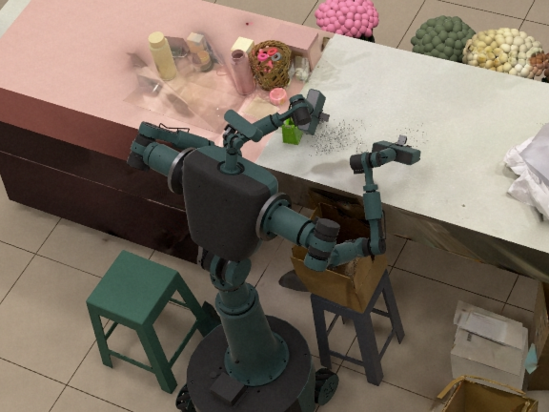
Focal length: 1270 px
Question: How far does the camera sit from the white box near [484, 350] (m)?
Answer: The z-distance from the camera to the white box near [484, 350] is 4.80 metres.

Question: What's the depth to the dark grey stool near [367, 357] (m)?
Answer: The distance between the lens and the dark grey stool near [367, 357] is 4.86 metres.

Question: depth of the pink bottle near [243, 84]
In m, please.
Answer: The distance from the camera to the pink bottle near [243, 84] is 4.84 metres.

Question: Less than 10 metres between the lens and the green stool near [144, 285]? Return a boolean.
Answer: true

